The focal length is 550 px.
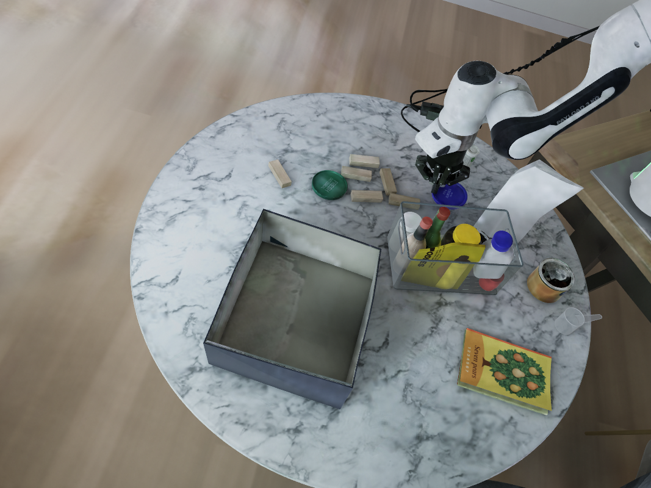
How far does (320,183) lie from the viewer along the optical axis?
4.402 ft

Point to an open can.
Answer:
(551,293)

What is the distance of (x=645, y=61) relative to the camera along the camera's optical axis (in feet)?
3.188

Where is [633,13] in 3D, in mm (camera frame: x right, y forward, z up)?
(537, 951, 402)

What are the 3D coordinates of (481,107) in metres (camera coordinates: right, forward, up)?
(0.302, 1.064, 0.266)

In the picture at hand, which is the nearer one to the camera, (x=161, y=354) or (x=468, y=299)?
(x=161, y=354)

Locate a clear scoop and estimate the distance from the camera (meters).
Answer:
[564, 324], 1.195 meters

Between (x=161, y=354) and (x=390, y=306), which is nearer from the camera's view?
(x=161, y=354)

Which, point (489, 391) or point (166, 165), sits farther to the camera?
point (166, 165)

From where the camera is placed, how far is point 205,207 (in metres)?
1.251

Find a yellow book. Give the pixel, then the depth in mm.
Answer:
(531, 387), 1118 mm

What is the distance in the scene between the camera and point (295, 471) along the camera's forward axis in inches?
38.06

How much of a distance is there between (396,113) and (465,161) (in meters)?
0.259

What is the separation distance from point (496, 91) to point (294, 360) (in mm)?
654

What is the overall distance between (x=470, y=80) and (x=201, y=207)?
24.95 inches

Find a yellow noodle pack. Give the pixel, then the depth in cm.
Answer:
(451, 254), 111.1 cm

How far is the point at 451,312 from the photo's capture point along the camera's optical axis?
120.4 cm

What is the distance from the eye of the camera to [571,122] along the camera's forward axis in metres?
1.019

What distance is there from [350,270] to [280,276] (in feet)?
0.507

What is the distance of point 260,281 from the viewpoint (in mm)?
1165

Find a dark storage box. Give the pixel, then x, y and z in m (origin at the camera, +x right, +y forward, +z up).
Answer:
[290, 322], at (-0.072, 1.122, -0.160)

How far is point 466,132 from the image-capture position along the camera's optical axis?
3.668 ft

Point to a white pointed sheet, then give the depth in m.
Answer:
(524, 211), 1.248 m
